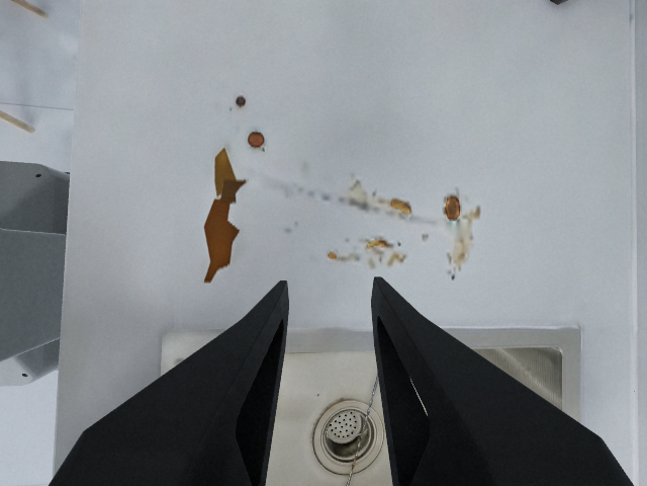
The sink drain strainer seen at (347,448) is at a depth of 47 centimetres.
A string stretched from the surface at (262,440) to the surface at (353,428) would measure 47 centimetres.
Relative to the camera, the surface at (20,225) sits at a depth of 60 centimetres.
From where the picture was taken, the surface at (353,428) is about 49 centimetres away.
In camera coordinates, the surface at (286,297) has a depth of 11 centimetres.
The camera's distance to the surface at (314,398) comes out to 44 centimetres.
